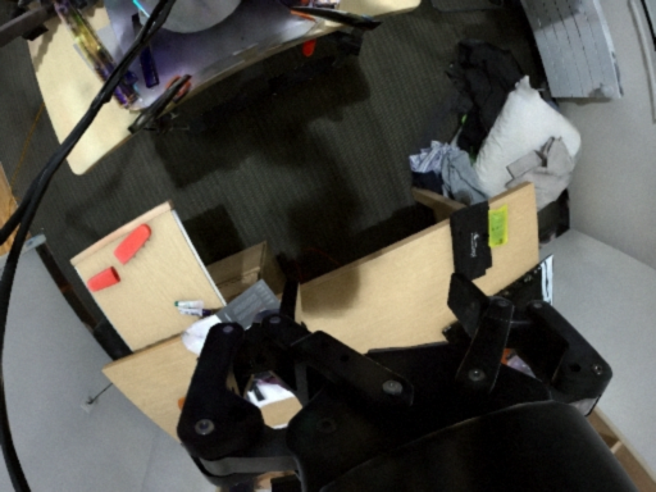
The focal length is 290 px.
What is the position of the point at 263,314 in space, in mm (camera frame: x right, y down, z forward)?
(-29, 31, 126)

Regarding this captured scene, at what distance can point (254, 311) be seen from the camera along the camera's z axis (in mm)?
566

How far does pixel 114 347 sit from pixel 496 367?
164.5cm

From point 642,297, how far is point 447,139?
1.299 meters

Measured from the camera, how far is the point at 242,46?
0.340 metres

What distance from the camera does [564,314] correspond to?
1.025 m

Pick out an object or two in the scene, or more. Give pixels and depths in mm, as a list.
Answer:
- yellow packet (497, 238): 594 mm
- grey cloth (557, 171): 873 mm
- brown box (236, 268): 1063 mm
- white pillow (514, 127): 941 mm

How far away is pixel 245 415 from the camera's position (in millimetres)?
68

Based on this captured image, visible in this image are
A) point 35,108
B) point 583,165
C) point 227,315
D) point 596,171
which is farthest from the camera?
point 583,165

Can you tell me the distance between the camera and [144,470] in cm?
104.6

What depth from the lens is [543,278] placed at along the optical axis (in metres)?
0.657

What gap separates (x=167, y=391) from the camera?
623mm

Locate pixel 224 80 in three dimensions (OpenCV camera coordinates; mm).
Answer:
(-433, -696, 1031)

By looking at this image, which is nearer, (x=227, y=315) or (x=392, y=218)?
(x=227, y=315)

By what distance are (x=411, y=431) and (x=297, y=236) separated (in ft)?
4.208

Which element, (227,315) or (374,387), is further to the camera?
(227,315)

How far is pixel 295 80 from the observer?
1018mm

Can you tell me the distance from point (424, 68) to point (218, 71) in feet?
3.747
